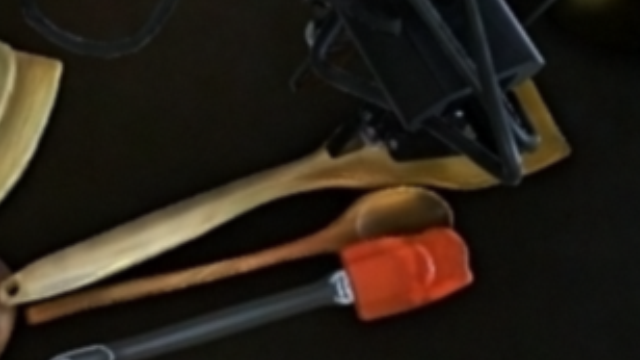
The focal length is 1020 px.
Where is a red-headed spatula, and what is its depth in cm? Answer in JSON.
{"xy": [381, 265], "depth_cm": 51.4}
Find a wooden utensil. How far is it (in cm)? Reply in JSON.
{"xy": [163, 234], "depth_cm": 53.2}
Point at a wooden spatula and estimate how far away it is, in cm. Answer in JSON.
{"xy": [28, 88], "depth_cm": 59.4}
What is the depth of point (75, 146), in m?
0.581
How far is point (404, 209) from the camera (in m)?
0.534
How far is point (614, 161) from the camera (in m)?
0.542
